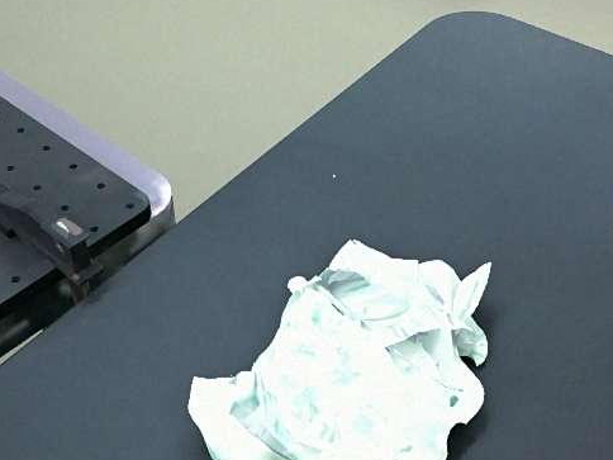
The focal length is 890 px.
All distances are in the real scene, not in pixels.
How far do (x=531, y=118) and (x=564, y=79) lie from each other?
61 millimetres

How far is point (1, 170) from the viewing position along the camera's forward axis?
2.006ft

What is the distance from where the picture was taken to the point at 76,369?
49.7cm

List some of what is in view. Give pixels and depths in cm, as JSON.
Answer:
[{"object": "crumpled white cloth", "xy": [408, 328], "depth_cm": 48.6}]

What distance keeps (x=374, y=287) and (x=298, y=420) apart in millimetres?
114

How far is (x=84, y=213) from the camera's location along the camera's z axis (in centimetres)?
58.1

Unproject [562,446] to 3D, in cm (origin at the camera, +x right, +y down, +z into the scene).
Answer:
(13.5, 11.4, 46.2)

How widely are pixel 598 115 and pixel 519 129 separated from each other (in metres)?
0.063

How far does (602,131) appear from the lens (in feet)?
2.150

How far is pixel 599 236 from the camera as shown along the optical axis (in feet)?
1.891

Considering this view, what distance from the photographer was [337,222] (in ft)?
1.917

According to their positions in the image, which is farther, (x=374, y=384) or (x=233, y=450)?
(x=374, y=384)

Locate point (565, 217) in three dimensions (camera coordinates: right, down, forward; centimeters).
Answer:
(17.0, -0.8, 58.9)

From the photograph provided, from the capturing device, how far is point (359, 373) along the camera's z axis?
17.87 inches

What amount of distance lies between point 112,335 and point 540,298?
0.256m

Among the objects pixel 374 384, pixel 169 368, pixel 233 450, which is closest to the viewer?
pixel 233 450

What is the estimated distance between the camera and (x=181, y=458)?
1.495ft
